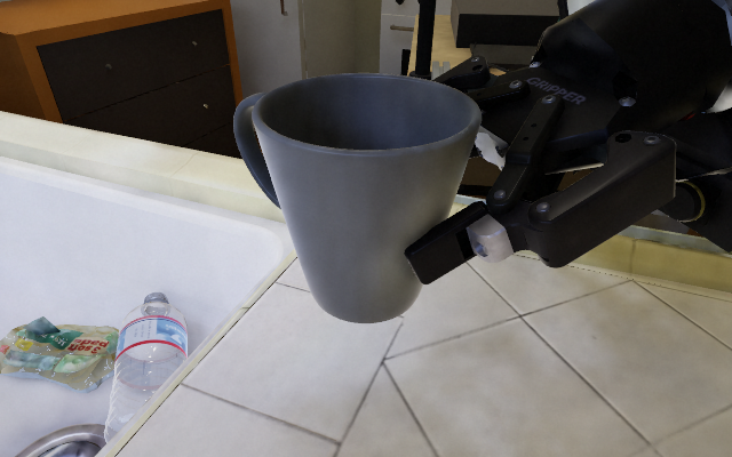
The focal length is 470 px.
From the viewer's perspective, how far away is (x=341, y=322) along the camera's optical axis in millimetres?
331

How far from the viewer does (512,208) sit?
184mm

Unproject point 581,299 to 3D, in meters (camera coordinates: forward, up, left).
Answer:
(0.351, -0.053, -0.161)

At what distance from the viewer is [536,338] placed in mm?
317

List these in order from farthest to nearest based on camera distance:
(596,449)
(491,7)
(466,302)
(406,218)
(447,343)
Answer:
(491,7) → (466,302) → (447,343) → (596,449) → (406,218)

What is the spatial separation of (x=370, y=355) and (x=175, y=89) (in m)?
1.805

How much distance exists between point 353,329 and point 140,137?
167.8 centimetres

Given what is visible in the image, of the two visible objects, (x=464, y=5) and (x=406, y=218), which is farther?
(x=464, y=5)

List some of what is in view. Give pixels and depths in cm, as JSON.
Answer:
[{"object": "grey mug", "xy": [329, 163], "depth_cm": 16.0}]

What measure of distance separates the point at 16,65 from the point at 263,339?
1.477 m

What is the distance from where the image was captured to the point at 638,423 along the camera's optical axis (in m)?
0.263

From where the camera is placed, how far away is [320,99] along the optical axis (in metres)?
0.228

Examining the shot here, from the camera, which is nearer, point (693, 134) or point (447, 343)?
point (693, 134)

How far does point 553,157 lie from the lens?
206 millimetres

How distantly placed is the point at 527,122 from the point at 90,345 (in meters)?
0.520

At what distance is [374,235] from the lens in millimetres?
181

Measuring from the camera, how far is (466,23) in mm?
1277

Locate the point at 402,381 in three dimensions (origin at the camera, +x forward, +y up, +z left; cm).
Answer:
(28.8, -9.4, -2.2)
